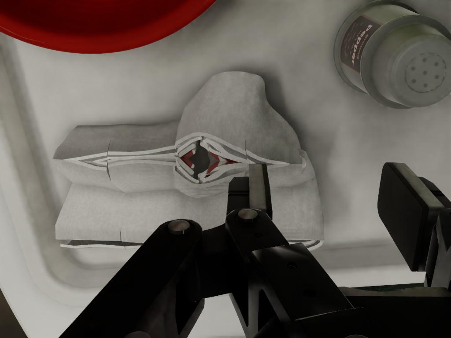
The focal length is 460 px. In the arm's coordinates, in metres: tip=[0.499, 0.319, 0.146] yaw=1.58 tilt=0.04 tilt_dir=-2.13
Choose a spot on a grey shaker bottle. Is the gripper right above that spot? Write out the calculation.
Grey shaker bottle: at (380, 65)
Spot straight below the gripper: (297, 117)
Gap right in the image ≈ 0.026 m
Gap up in the image ≈ 0.039 m
Image right, in the arm's axes = (cos(yaw), sin(yaw)) = (cos(1.58), sin(1.58)) = (-0.009, 1.000)
Image up, in the arm's axes = (-sin(yaw), cos(yaw)) = (-1.000, -0.009)
Move = gap right × image right + gap up × image up = 0.026 × (-0.009, 1.000) + 0.039 × (-1.000, -0.009) = (-0.039, 0.026) m
New position = tip + move = (0.499, 0.319) + (-0.039, 0.026) = (0.460, 0.345) m
Length of the move = √((-0.039)² + 0.026²) = 0.047 m
Lined up (within 0.02 m)? 0.047 ≥ 0.02, so no
